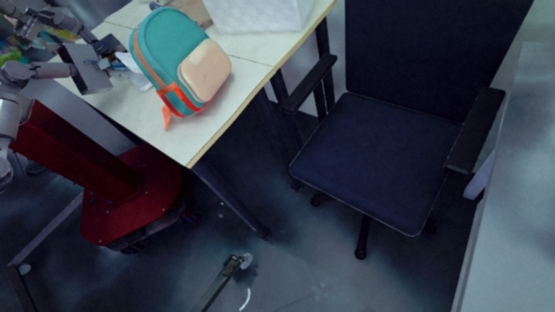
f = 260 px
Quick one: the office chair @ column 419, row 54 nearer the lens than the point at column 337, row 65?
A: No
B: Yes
B
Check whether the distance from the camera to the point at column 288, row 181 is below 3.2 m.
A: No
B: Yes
B
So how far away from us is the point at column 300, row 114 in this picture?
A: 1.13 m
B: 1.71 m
B
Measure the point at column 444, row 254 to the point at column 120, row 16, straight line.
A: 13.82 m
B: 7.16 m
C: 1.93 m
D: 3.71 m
C
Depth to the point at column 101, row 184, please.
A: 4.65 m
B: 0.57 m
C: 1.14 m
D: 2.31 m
C
